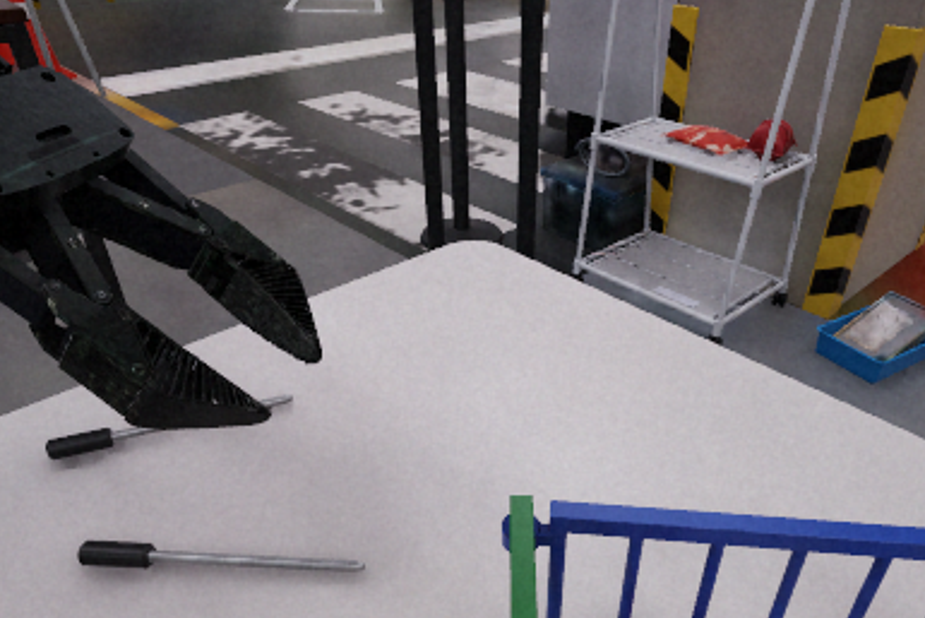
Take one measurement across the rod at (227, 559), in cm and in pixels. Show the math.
Actual size ~ 14.5 cm
Endpoints: (77, 552), (364, 566)
Size in pixels = sqrt((364 - 77)**2 + (566 - 552)**2) = 287 px
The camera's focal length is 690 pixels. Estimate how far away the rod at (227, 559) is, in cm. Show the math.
Distance from the camera = focal length * actual size / size in pixels = 690 * 14.5 / 287 = 34.9 cm
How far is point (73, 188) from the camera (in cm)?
29.7
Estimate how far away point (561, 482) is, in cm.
40.8
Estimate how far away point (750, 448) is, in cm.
43.2
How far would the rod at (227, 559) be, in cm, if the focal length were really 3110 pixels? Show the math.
Distance from the camera = focal length * actual size / size in pixels = 3110 * 14.5 / 287 = 157.1 cm
